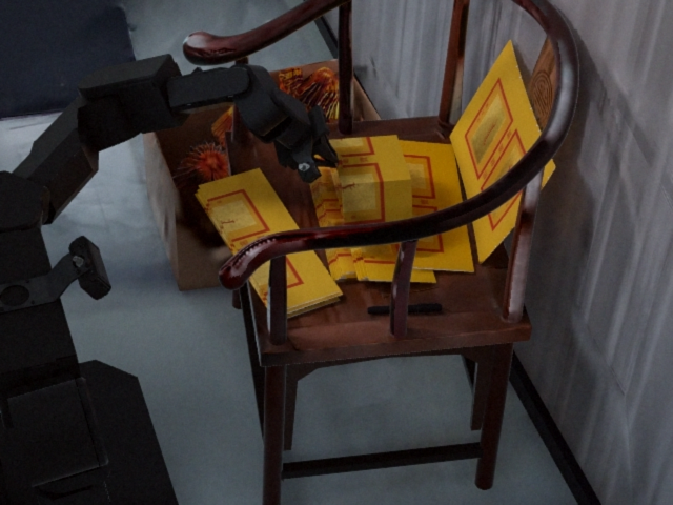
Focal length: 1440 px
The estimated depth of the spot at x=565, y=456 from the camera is 2.72m.
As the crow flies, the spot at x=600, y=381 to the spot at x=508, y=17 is 0.67m.
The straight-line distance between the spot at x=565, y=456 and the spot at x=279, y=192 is 0.74m.
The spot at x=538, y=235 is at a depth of 2.66m.
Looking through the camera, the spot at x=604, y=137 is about 2.33m away.
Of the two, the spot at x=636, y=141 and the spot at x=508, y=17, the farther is the spot at x=508, y=17.
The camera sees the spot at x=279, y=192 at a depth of 2.61m.
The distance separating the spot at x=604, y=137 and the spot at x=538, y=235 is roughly 0.37m.
